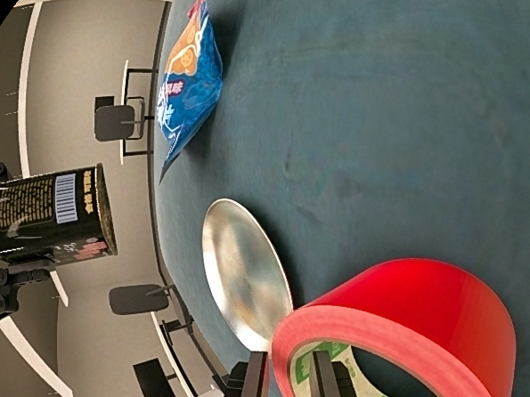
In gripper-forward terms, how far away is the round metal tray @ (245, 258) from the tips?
10.9 centimetres
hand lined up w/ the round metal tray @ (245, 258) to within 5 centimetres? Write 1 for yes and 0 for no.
1
